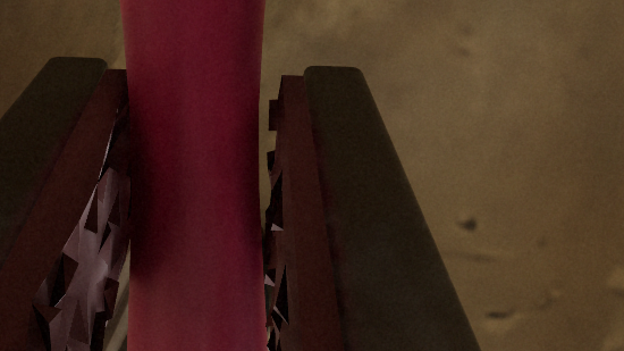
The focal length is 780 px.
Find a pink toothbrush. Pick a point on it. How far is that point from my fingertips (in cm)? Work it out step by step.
Where the fingertips would meet: at (204, 151), depth ≈ 7.4 cm
Pink toothbrush: at (188, 243), depth ≈ 6.4 cm
Forward = object depth - fingertip depth = 6.4 - 7.4 = -1.0 cm
Right of the fingertips ≈ 0.0 cm
Down from the fingertips ≈ 0.6 cm
Straight-line distance = √(forward² + right² + down²) = √((-1.0)² + 0.0² + 0.6²) = 1.2 cm
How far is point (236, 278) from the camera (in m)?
0.066
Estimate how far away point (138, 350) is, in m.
0.069
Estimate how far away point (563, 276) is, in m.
0.153
